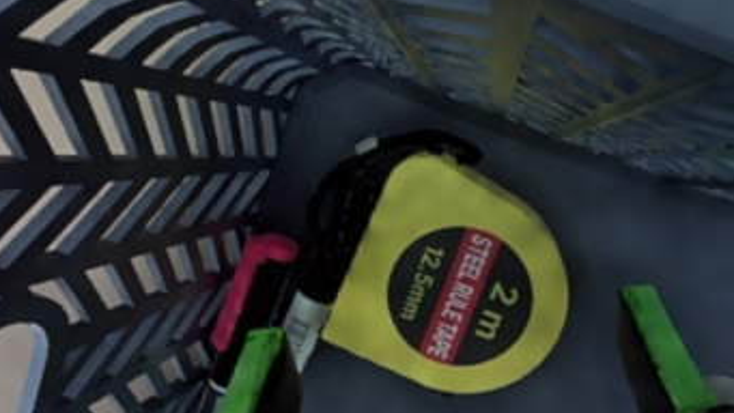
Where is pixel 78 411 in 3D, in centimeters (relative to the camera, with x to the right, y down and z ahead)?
(-5.6, 4.1, 12.7)

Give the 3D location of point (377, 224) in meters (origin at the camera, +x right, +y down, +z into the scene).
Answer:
(0.004, 0.005, 0.145)

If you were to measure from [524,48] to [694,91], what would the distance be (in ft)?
0.061

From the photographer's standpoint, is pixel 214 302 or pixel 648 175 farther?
pixel 214 302

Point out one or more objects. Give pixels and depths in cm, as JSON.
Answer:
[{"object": "small yellow tape measure", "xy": [459, 315], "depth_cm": 14.4}]

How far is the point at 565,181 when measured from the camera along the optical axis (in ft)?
0.499

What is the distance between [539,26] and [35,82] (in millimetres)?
178

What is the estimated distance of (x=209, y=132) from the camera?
13.0cm

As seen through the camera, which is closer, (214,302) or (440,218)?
(440,218)

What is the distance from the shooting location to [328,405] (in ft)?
0.593

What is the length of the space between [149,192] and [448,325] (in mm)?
76

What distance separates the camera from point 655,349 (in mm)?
108

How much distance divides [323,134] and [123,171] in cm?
6.7

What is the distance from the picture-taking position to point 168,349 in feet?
0.506

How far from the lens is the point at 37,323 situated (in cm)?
10.5

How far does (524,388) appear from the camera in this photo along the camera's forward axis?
0.541 ft

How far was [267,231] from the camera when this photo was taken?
0.175 metres
